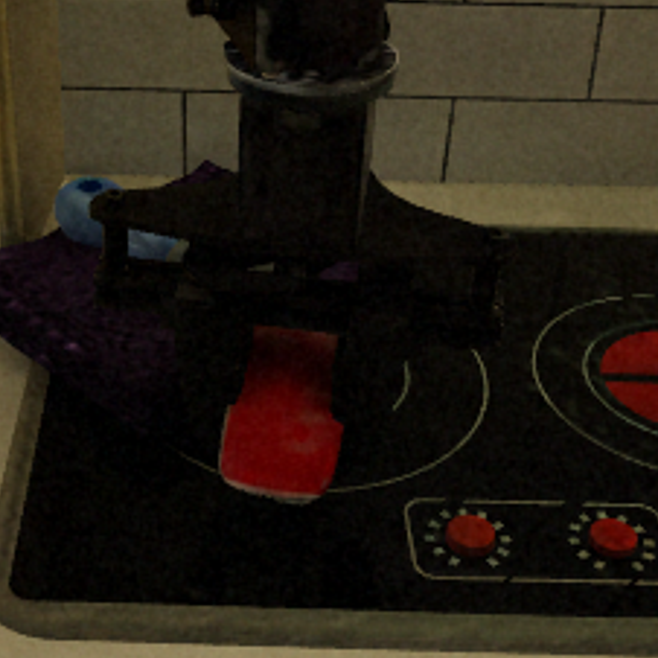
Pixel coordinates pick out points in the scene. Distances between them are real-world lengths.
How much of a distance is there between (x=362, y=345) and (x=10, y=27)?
0.17 meters

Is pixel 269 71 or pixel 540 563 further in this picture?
pixel 540 563

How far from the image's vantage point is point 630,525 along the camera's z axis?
0.39 m

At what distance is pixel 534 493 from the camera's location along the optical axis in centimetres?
39.5

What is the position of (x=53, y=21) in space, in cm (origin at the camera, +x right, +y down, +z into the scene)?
(-9.6, -10.8, 49.3)

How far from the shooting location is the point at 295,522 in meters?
0.38

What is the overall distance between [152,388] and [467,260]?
0.10 m

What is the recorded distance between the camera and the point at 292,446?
353 millimetres

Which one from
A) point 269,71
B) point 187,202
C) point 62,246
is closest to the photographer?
point 269,71

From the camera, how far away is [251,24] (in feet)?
0.99

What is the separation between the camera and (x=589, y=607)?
0.36 metres

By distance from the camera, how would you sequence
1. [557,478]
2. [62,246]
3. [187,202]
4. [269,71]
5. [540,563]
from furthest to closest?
1. [62,246]
2. [557,478]
3. [540,563]
4. [187,202]
5. [269,71]

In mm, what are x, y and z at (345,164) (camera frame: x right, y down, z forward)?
(4, -37, 319)

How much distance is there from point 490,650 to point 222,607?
0.212ft

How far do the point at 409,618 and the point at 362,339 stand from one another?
7.0 cm

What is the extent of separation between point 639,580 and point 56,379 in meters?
0.17

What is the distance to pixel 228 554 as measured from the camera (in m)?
0.37

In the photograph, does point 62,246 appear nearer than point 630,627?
No

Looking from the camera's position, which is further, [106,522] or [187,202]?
[106,522]

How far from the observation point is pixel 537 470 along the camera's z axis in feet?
1.32

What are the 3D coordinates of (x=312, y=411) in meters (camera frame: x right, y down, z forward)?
(-0.004, 0.020, 0.356)

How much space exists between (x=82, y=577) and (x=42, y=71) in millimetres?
196

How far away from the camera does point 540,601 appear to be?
14.26 inches
